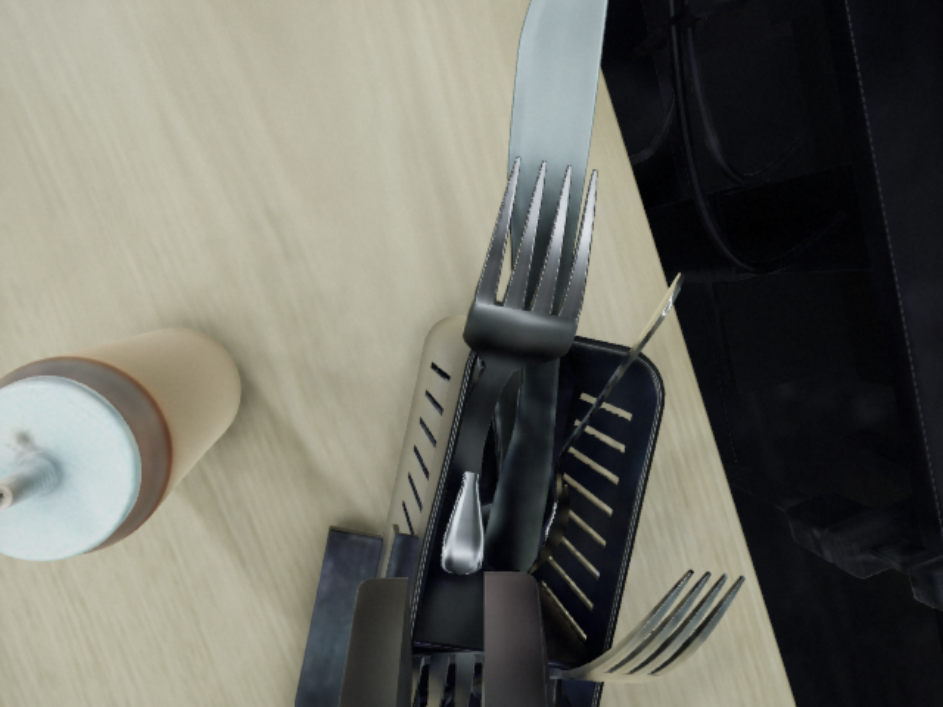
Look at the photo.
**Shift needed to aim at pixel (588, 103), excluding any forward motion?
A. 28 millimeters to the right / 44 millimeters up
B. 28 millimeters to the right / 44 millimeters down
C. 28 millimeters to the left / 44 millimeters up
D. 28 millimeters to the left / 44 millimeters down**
A

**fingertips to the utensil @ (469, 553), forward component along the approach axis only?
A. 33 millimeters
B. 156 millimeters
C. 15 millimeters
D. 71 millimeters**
B

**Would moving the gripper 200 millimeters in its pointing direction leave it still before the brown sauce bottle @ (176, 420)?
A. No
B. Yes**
A

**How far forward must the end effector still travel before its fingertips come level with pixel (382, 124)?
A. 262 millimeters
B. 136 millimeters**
A

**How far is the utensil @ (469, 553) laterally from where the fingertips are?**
2 millimeters to the right

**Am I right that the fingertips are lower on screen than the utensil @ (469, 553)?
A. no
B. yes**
B

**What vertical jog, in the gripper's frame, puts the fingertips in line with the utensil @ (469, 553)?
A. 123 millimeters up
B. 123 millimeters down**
B

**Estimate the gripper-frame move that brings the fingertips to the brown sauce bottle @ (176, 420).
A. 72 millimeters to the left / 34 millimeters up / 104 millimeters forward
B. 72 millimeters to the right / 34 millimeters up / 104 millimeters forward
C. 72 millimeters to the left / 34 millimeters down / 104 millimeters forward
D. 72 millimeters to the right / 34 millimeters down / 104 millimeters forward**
C

